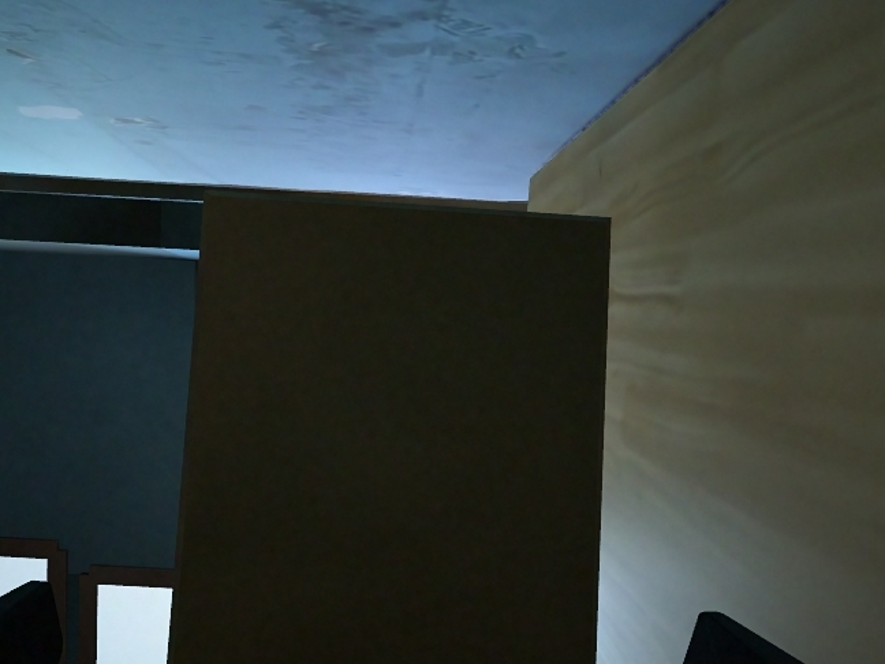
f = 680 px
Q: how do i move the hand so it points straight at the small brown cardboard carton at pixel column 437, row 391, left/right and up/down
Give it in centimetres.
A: 1.2 centimetres right and 1.9 centimetres up should do it.
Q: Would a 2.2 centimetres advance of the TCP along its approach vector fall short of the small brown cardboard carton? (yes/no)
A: yes
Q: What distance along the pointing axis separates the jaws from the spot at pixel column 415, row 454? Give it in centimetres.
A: Looks like 3.8 centimetres.
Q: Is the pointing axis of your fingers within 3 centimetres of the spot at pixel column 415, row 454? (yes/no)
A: yes
